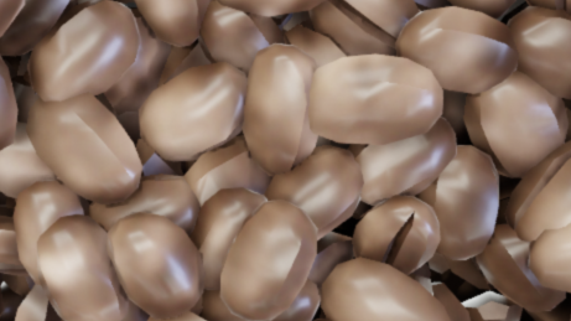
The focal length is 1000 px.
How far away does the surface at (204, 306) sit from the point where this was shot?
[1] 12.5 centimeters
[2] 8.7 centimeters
[2] 8.7 centimeters
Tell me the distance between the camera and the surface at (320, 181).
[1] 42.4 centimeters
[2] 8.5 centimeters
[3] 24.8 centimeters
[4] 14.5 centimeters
[2] 8.5 centimeters
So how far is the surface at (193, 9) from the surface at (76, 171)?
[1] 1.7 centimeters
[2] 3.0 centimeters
[1] 1.7 centimeters
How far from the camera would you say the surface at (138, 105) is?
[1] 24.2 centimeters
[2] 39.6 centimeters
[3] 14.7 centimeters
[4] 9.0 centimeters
[4] 9.0 centimeters
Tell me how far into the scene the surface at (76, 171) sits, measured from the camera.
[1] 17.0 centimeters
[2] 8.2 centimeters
[2] 8.2 centimeters
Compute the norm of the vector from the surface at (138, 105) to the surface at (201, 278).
1.7 centimeters
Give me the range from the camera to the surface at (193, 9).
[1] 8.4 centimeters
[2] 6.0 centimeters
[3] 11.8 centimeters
[1] 8.4 centimeters
